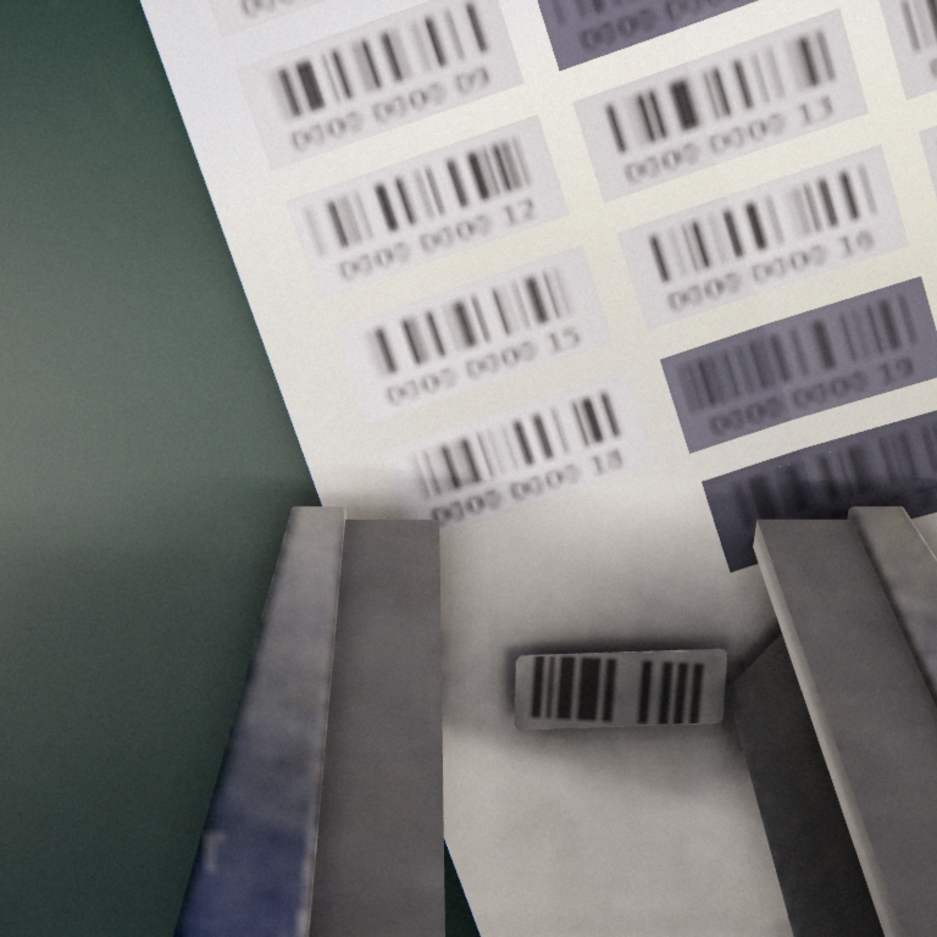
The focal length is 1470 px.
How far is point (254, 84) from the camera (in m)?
0.12
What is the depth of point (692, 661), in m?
0.13
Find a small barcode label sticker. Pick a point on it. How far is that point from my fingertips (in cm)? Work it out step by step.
Where the fingertips would meet: pixel (591, 621), depth ~ 12.2 cm
Small barcode label sticker: pixel (660, 688), depth ~ 12.6 cm
Forward = object depth - fingertip depth = 12.6 - 12.2 = 0.4 cm
Right of the fingertips ~ 0.6 cm
Down from the fingertips ~ 0.6 cm
Straight-line distance = sqrt(forward**2 + right**2 + down**2) = sqrt(0.4**2 + 0.6**2 + 0.6**2) = 0.9 cm
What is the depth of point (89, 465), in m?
0.13
